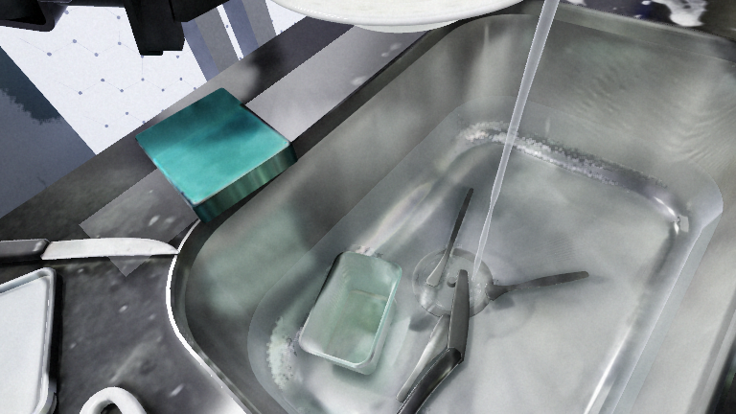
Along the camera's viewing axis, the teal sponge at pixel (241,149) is 31.9 cm out.
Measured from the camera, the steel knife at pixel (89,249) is 29.4 cm away.
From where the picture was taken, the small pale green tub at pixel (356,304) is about 43.6 cm away.
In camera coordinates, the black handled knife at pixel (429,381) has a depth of 37.3 cm.
